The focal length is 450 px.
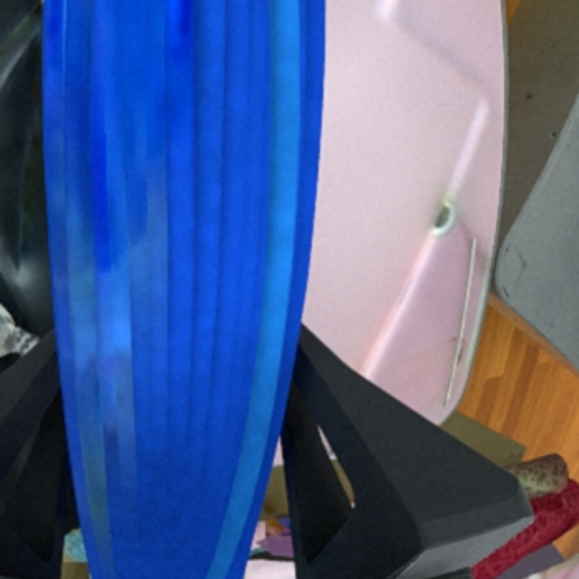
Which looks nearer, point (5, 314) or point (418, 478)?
point (418, 478)

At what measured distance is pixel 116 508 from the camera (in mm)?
87

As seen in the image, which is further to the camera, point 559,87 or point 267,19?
point 559,87

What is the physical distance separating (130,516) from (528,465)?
536 mm

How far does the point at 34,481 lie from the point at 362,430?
75 mm

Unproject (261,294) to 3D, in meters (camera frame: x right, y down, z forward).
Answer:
(-0.005, 0.001, 0.080)

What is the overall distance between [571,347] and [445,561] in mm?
528

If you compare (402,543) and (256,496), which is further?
(256,496)

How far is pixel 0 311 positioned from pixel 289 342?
14.3 centimetres

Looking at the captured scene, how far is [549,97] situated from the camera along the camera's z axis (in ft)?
1.285

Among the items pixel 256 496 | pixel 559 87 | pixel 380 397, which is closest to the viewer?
pixel 380 397

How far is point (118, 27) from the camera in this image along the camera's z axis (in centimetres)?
5.6

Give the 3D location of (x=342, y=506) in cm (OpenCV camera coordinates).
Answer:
(1.4, 5.1, 9.7)

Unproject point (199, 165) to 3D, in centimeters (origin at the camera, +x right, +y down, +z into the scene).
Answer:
(-1.4, -2.0, 6.8)

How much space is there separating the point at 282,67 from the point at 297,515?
0.092m

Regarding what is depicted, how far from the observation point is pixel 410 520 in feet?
0.161

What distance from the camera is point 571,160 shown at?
1.237 ft

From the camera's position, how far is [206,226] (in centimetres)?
7.1

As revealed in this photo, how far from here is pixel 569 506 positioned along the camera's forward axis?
483 millimetres

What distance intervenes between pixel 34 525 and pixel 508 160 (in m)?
0.482

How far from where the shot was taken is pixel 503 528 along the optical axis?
0.049m

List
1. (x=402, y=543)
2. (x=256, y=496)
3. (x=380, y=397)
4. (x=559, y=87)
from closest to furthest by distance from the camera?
(x=402, y=543)
(x=380, y=397)
(x=256, y=496)
(x=559, y=87)

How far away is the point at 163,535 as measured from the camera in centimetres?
9.3
